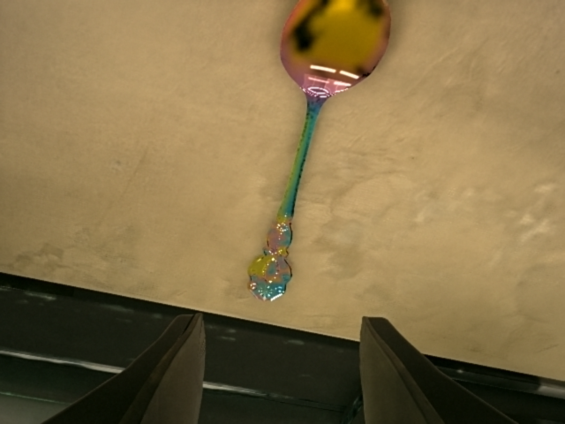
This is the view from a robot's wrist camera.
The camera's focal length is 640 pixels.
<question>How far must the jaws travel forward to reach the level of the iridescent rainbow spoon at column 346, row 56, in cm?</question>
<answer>15.2 cm from the fingertips.</answer>
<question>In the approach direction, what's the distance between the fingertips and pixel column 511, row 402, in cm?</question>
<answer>11.7 cm along the approach axis.</answer>
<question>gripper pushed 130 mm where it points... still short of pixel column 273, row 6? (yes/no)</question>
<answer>yes</answer>
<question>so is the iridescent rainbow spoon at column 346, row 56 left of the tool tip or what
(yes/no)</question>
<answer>no</answer>
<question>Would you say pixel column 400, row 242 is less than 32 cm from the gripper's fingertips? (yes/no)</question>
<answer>yes</answer>
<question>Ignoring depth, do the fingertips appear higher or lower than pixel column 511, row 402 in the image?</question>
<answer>In the image, the fingertips appear higher than pixel column 511, row 402.</answer>
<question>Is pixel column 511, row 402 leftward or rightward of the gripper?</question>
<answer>For pixel column 511, row 402, it's right.</answer>
